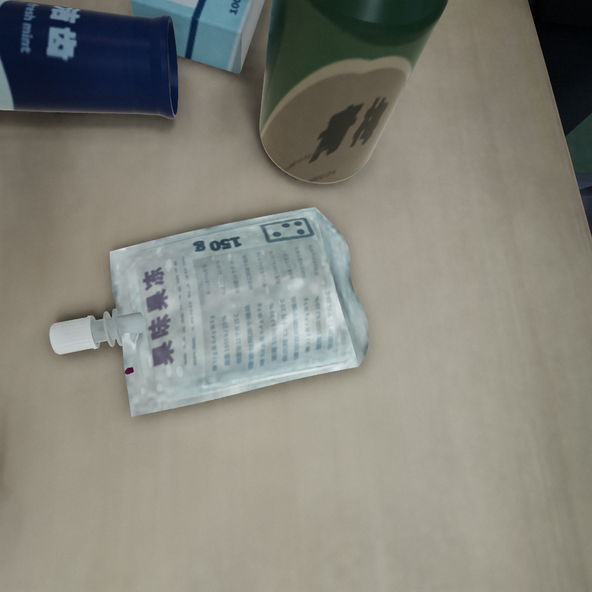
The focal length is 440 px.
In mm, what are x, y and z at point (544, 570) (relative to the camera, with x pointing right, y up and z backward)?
(113, -125, -202)

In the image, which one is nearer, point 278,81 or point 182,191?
point 278,81

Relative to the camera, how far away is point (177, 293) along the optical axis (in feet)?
0.636

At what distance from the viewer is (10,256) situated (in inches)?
8.26

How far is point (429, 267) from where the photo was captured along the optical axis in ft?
0.791

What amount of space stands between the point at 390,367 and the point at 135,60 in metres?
0.189

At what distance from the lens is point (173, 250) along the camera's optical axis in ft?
0.681

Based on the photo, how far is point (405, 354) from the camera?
0.224 meters

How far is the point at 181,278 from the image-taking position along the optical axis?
0.644ft

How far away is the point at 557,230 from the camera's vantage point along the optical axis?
261 mm

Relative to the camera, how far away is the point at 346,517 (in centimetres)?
19.6

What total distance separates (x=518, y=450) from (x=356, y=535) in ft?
0.297

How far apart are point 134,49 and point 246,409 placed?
0.173m

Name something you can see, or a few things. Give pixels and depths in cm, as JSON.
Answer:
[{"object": "silvery drink pouch", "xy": [228, 305], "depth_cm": 19.2}]

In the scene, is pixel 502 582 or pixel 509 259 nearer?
pixel 502 582

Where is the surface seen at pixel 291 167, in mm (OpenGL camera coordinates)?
(-3, 67, -231)

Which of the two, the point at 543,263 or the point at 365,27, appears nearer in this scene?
the point at 365,27

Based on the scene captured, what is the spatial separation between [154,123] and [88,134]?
1.37 inches
